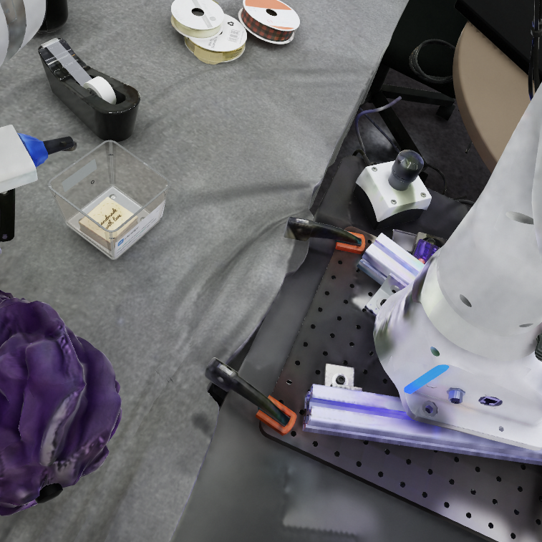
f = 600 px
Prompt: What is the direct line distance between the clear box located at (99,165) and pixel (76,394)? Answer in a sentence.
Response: The clear box located at (99,165) and pixel (76,394) sit about 14.5 inches from each other.

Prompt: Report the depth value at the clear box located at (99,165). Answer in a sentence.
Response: From where the picture was taken, the clear box located at (99,165) is about 29.0 inches away.

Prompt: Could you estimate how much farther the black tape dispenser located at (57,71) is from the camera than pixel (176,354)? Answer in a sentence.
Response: From the camera, the black tape dispenser located at (57,71) is more distant than pixel (176,354) by 4.8 inches.

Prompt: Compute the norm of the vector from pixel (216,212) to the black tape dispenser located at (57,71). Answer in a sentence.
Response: Pixel (216,212) and the black tape dispenser located at (57,71) sit about 11.2 inches from each other.

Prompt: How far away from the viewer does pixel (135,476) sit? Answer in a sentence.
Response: As far as I can tell, pixel (135,476) is 23.6 inches from the camera.

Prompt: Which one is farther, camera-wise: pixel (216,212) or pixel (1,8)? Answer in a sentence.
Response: Between pixel (216,212) and pixel (1,8), the object deeper in the scene is pixel (216,212).

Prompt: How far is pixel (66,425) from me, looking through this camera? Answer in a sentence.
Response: From the viewpoint of this photo, pixel (66,425) is 18.2 inches away.

